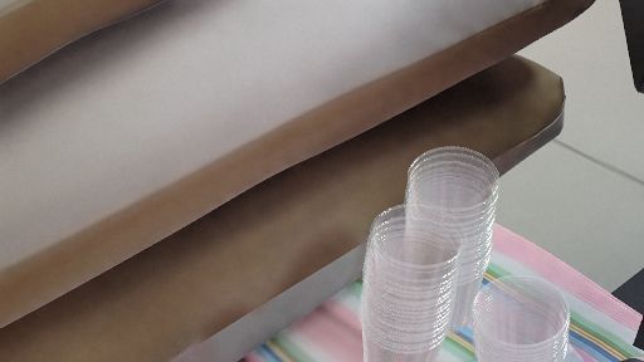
The distance between the lens and the cup @ (453, 175) is one hundred centimetres.
Of the spot at pixel (120, 150) and the spot at pixel (313, 210), the lower depth value goes to the spot at pixel (120, 150).
The depth of the clear plastic cups @ (538, 319) is ninety-six centimetres.
